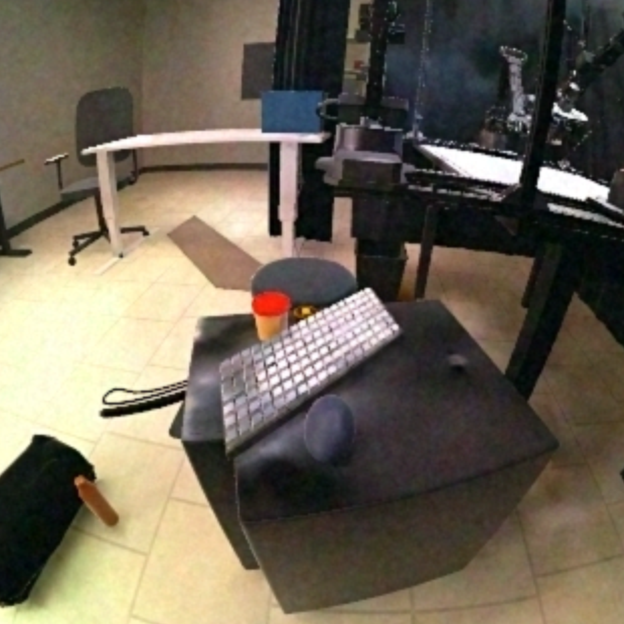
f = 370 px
Operator: Does the mouse or the blue box @ (284, 115) sit farther from the camera?
A. the blue box
B. the mouse
Robot: A
Operator: Estimate the distance from the camera to the reddish-brown bottle.
A. 59 centimeters
B. 30 centimeters
Robot: A
Operator: What width must the gripper clear to close on the mouse?
A. 6 centimeters
B. 3 centimeters
Robot: A
